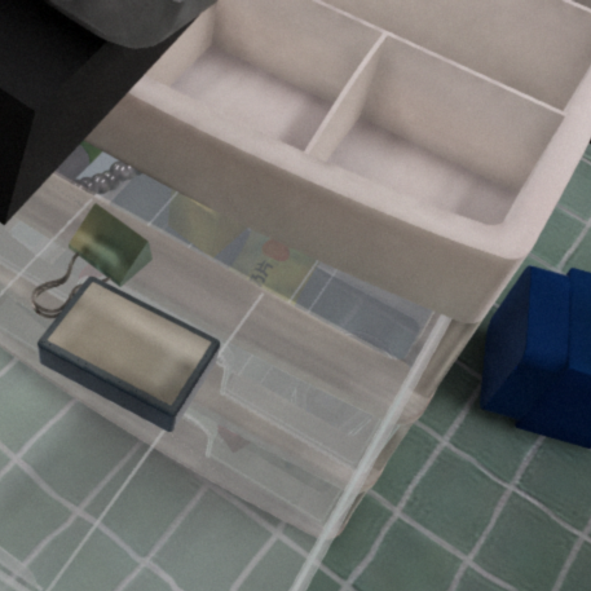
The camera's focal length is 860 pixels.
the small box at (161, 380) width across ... 3.4 cm
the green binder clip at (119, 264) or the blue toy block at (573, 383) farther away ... the blue toy block
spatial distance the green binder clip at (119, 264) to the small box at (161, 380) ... 5.3 cm
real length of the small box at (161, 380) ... 5.3 cm
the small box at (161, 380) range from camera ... 27.4 cm
